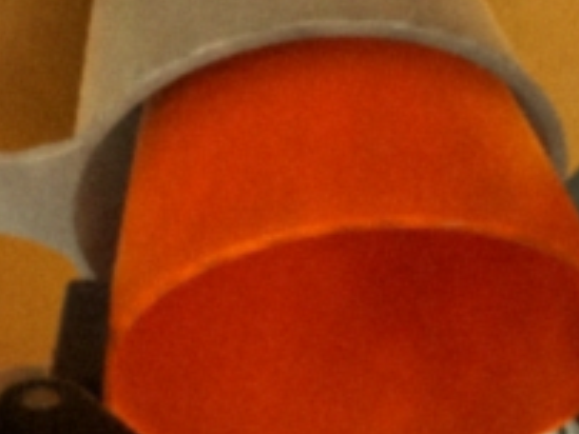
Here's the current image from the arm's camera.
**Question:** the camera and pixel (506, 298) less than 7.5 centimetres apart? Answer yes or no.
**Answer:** No.

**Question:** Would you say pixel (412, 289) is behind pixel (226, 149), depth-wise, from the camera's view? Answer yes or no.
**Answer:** Yes.

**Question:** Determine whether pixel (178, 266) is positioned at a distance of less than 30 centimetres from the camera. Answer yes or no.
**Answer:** Yes.

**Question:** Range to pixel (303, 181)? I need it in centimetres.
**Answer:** Approx. 12.8 centimetres.

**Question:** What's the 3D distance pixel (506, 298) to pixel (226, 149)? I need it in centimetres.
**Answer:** Approx. 6.7 centimetres.

